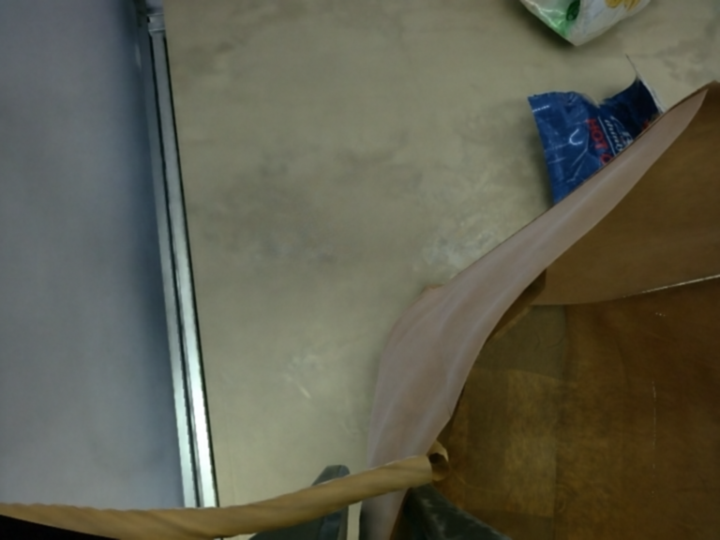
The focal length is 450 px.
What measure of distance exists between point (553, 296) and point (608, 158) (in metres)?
0.157

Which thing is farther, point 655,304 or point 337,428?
point 337,428

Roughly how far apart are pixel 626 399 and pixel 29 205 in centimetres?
40.7

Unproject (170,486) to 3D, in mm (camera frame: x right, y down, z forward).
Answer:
(-160, 182, 376)

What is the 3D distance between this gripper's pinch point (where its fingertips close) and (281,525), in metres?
0.058

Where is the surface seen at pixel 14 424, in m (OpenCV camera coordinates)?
(-0.165, 0.074, 0.213)

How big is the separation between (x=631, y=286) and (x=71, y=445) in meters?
0.333

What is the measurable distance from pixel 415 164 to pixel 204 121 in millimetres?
196

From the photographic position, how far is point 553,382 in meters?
0.364

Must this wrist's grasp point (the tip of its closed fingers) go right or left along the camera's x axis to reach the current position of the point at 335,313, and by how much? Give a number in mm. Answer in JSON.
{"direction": "left", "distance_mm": 23}

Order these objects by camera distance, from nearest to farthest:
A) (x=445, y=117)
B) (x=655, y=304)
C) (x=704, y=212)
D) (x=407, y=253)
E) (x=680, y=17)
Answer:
(x=704, y=212) → (x=655, y=304) → (x=407, y=253) → (x=445, y=117) → (x=680, y=17)

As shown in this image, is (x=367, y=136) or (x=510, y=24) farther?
(x=510, y=24)

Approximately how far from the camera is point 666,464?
283 millimetres

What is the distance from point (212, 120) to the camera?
0.407 m

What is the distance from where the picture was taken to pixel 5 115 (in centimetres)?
24.6

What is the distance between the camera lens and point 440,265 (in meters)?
0.387

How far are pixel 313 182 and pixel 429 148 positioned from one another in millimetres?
111

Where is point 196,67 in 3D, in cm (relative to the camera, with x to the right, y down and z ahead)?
(-15.3, -18.9, 41.8)

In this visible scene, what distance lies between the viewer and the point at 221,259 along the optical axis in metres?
0.380

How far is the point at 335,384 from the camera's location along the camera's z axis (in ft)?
1.186

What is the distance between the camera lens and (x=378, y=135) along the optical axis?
0.411 meters

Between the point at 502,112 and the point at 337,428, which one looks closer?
the point at 337,428

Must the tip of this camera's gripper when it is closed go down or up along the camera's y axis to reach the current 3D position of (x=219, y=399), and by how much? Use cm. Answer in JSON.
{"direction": "down", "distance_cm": 5.8}

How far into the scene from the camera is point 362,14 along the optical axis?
1.437ft

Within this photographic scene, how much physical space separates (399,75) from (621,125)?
8.18 inches

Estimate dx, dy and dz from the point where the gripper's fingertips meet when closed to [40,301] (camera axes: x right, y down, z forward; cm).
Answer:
(-18.0, -2.8, 13.7)

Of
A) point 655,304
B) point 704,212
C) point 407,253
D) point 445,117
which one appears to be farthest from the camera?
point 445,117
